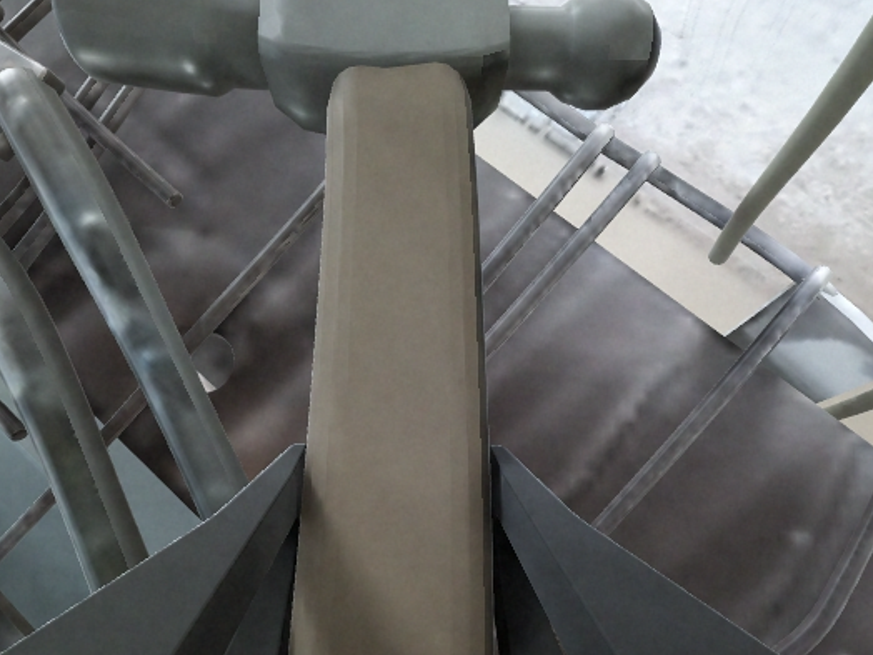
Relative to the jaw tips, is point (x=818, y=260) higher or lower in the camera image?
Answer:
In the camera image, point (x=818, y=260) appears higher than the jaw tips.
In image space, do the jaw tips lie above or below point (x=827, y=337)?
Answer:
In the 2D image, the jaw tips are below point (x=827, y=337).
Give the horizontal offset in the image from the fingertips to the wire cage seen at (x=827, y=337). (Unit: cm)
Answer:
12.7 centimeters right or so.
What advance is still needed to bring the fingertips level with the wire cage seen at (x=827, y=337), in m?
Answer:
0.055 meters ahead.
